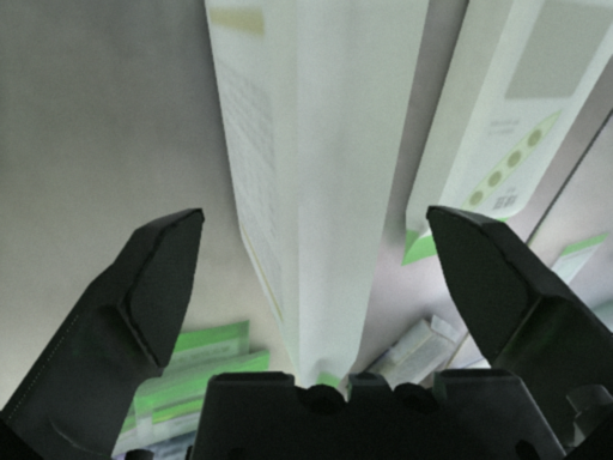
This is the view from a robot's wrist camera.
whats the distance gripper tips -> the surface at 297,382
Don't use digits.
Three hundred seventy millimetres

how far forward must the claw go to be level with the surface at 401,338
Don't use digits.
One hundred sixty-eight millimetres

Which way to the surface at 511,132 from the tool tip, left or right?
Right

Left or right of the gripper: the surface at 401,338?
Right

Is the surface at 511,132 beyond where the jaws end up after a 220 millimetres advance along their pointing direction? (yes/no)
No

